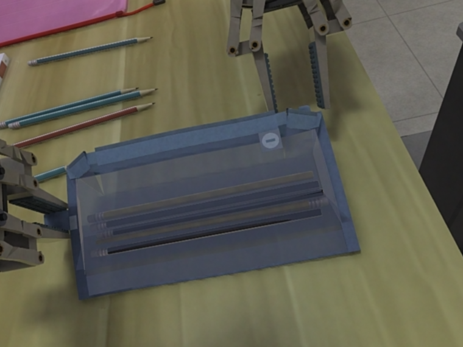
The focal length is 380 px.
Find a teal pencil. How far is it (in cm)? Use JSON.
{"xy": [113, 99], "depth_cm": 44.4}
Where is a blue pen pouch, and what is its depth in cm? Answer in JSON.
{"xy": [198, 176], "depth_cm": 29.6}
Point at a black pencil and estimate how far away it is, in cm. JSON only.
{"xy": [259, 224], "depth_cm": 29.1}
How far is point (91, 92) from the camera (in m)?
0.473
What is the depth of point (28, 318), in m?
0.310
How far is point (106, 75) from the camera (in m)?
0.487
